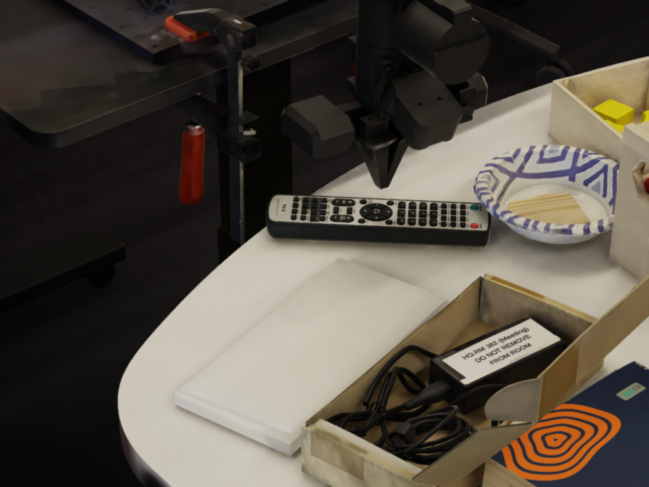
[request] How far away does the power adapter located at (502, 361) sit from the point where this was shot? (Unit: m) No need to be exact. Number only.
[reply] 1.6
[request] Work out how far the remote located at (403, 213) is from the camera's viewpoint. (Unit: m) No need to be exact. Number only.
[reply] 1.8
[request] how far away is the spot at pixel (315, 383) from the camera in this shot
(Unit: m) No need to be exact. Number only.
[reply] 1.6
[request] What depth would a depth sensor at the camera report for the spot at pixel (303, 36)? (Unit: m) No need to be exact. Number only.
[reply] 1.8
[request] Is the spot at pixel (89, 345) at a shallower depth than the spot at pixel (270, 94)? Answer yes or no.
[reply] no
[request] Depth estimate for the spot at pixel (16, 435), please. (Unit: m) No need to be exact. Number only.
[reply] 2.7
